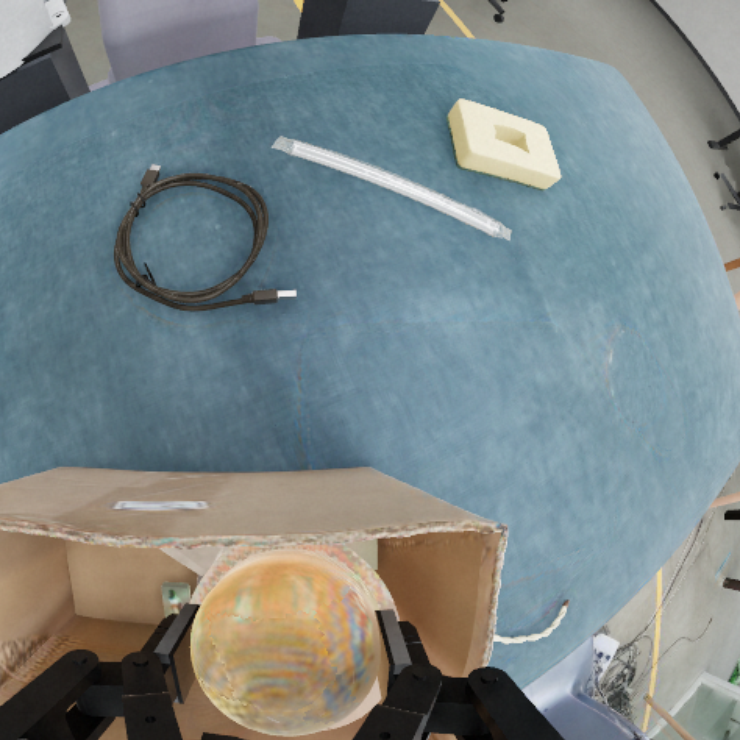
Input: In the direction the fingers point, how far is the wrapped tube at x=292, y=147 ahead of the jaws?
1) 0.091 metres
2) 0.210 metres
3) 0.060 metres
4) 0.138 metres
Output: 4)
Input: In the direction the fingers point, how far is the yellow sponge at x=514, y=141 ahead of the jaws?
1) 0.254 metres
2) 0.521 metres
3) 0.364 metres
4) 0.177 metres
Output: 4)
Input: Left or right of the gripper: the yellow sponge at x=514, y=141?
1) left
2) right
Output: 2)
Input: According to the camera on the gripper, do we move up or down to point at the wrapped tube at x=292, y=147?
1) down
2) up
Output: 2)
